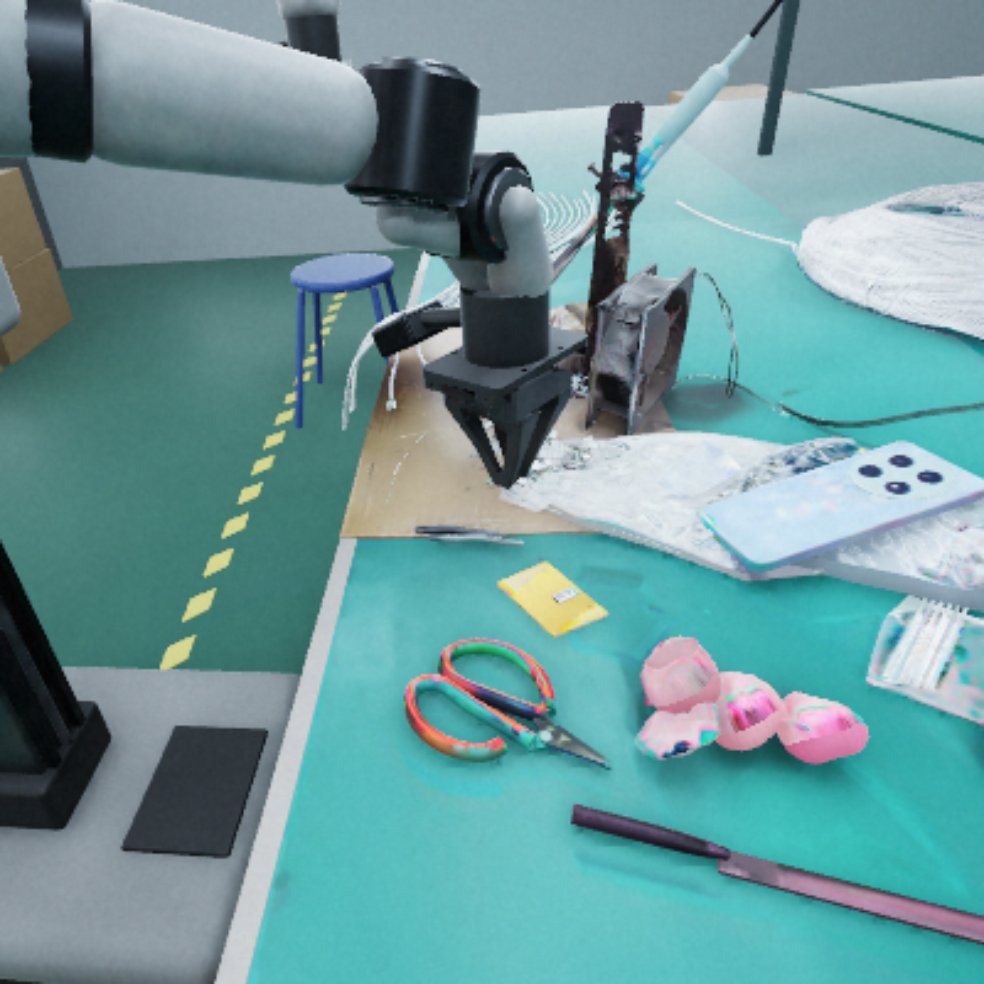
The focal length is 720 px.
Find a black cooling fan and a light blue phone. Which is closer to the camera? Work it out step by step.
Black cooling fan: at (648, 370), depth ≈ 63.0 cm
Light blue phone: at (798, 500), depth ≈ 49.0 cm
Compare the depths: 49.0 < 63.0
Closer: light blue phone
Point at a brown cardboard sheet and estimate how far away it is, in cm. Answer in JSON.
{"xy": [436, 463], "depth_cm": 61.9}
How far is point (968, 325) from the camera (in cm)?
73.6
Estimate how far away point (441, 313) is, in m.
0.498
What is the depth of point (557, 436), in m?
0.641
